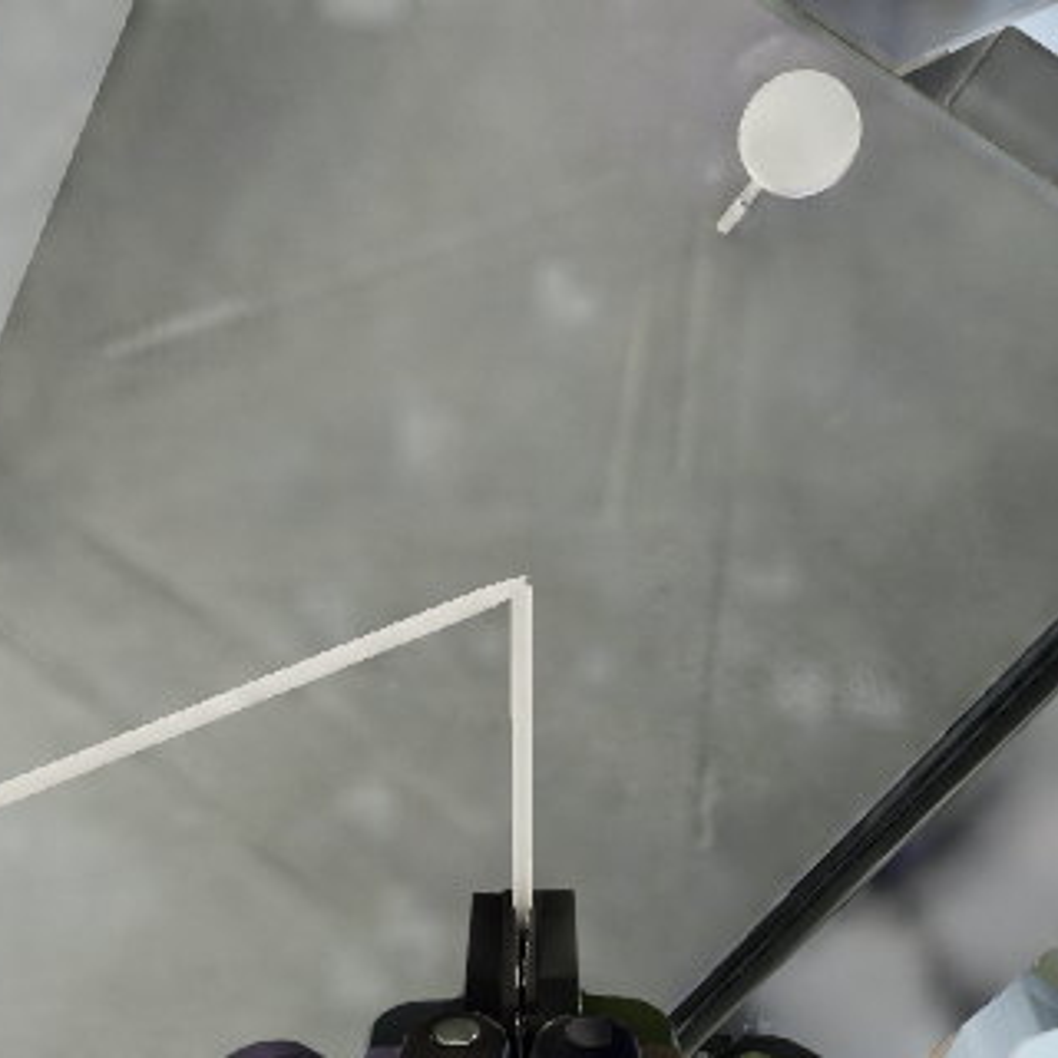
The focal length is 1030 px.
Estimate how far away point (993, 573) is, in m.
0.320
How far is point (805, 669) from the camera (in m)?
0.344
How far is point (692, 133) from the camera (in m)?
0.295
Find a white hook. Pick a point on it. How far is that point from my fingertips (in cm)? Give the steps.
Where the fingertips would meet: pixel (524, 949), depth ≈ 16.1 cm
White hook: pixel (785, 133), depth ≈ 28.0 cm
Ahead = object depth − fingertip depth = 28.0 − 16.1 = 11.9 cm
Right of the fingertips ≈ 7.0 cm
Down from the fingertips ≈ -17.2 cm
Straight-line distance = √(ahead² + right² + down²) = √(11.9² + 7.0² + (-17.2)²) = 22.1 cm
